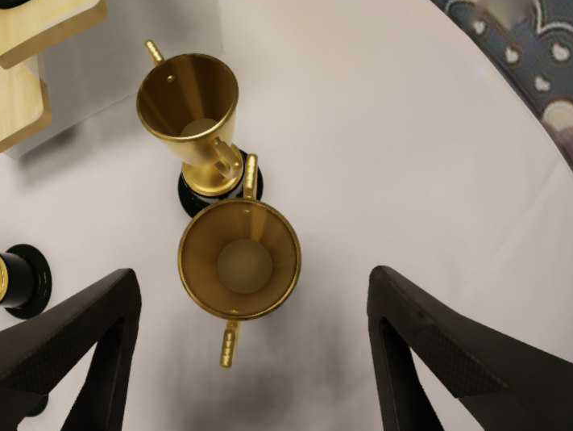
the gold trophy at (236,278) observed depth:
12.2 cm
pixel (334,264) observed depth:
18.2 cm
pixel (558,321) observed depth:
18.4 cm
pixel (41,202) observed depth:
17.4 cm
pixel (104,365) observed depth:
7.5 cm
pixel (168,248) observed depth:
17.6 cm
